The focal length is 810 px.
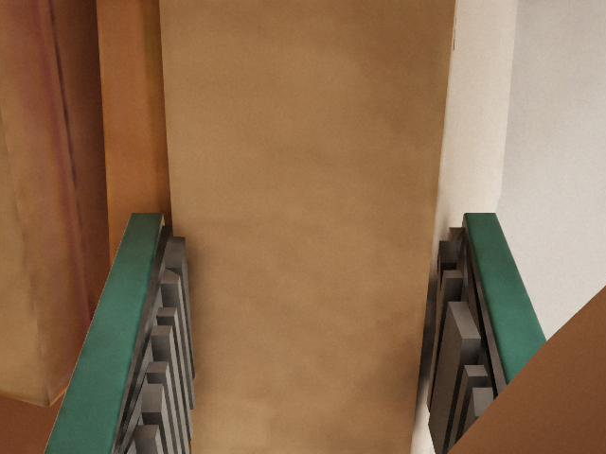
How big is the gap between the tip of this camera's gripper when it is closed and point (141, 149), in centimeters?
3.0

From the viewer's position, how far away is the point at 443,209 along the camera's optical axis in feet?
0.321

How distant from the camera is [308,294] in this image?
3.89 inches

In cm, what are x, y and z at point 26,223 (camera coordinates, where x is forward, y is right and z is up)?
(11.3, -3.9, 0.0)

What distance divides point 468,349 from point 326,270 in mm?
20

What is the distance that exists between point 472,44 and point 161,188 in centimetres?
4.6

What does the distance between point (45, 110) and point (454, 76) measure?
5.9cm

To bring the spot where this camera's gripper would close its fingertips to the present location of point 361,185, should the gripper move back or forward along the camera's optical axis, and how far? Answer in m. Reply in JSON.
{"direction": "back", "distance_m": 0.018}

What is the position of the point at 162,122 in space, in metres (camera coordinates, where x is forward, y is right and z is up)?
(0.109, -0.019, 0.014)

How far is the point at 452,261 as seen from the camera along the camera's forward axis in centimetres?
9.7

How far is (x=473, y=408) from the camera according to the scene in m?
0.080

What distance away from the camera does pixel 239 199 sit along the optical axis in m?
0.096

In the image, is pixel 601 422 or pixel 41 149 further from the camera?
pixel 41 149

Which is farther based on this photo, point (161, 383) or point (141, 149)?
point (141, 149)

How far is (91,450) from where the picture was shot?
0.075 meters

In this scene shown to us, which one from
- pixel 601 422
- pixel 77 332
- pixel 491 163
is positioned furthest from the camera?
pixel 491 163

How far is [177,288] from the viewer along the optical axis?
0.093 m

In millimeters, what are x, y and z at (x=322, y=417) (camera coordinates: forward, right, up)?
(106, 3, -25)

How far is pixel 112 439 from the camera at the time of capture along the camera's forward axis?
0.249ft

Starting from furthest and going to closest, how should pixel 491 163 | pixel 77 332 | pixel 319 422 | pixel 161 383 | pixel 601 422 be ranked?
pixel 491 163 > pixel 77 332 > pixel 319 422 > pixel 161 383 > pixel 601 422

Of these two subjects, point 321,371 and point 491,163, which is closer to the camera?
point 321,371

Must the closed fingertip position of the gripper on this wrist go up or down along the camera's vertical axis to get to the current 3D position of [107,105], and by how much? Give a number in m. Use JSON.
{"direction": "up", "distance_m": 0.025}

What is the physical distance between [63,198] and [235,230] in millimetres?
37

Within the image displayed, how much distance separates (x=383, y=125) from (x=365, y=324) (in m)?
0.025

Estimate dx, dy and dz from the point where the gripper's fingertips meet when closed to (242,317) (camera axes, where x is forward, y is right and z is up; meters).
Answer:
(-0.007, -0.009, -0.003)

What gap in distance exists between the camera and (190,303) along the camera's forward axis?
103mm

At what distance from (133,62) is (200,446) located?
0.054 m
